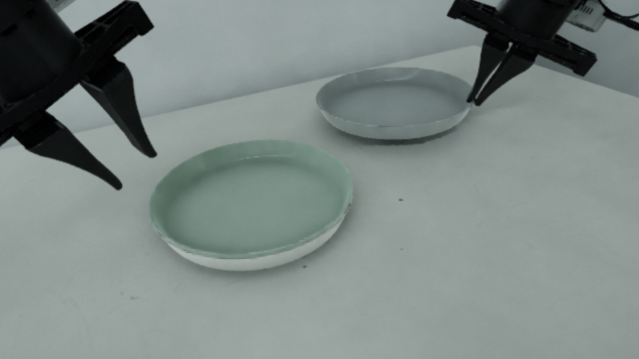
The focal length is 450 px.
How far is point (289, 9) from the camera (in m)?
0.644
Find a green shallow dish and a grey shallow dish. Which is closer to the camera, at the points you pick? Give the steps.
Green shallow dish: pixel (249, 184), depth ≈ 44.6 cm
Grey shallow dish: pixel (376, 100), depth ≈ 57.3 cm
Compare the depths: 44.6 < 57.3
Closer: green shallow dish
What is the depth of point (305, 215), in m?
0.394
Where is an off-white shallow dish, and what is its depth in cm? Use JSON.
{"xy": [252, 261], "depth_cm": 33.6}
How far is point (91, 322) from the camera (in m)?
0.325
